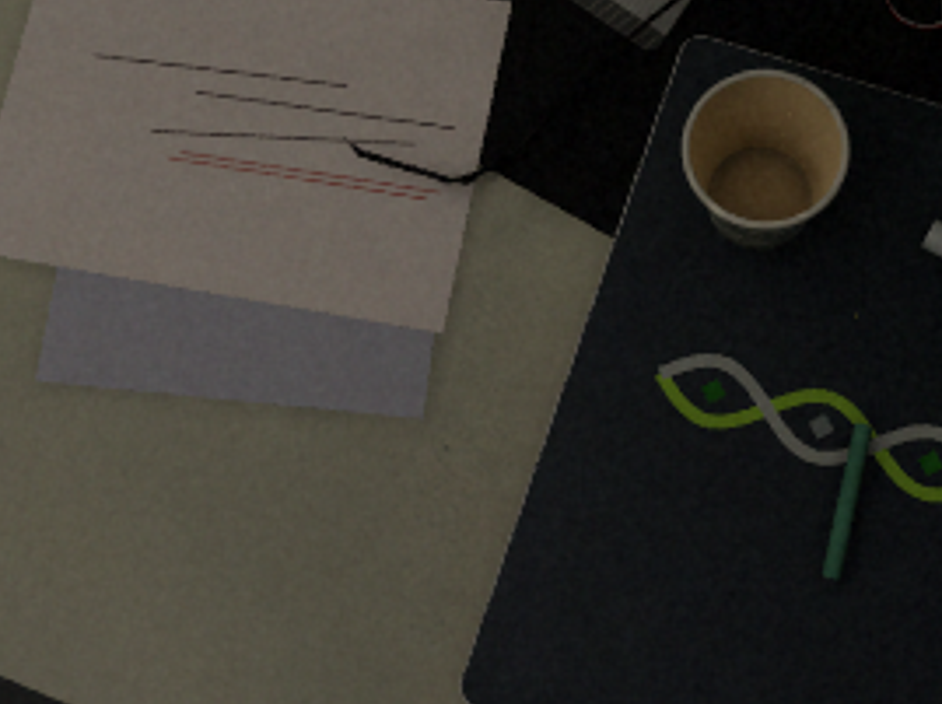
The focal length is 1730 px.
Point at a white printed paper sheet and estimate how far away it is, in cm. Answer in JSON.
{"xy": [250, 117], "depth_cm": 98.2}
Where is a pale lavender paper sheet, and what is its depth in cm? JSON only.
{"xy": [127, 344], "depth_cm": 94.9}
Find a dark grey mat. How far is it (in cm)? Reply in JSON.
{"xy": [684, 593], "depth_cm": 89.0}
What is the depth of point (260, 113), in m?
0.982
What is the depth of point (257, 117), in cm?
98.1
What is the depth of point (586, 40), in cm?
98.2
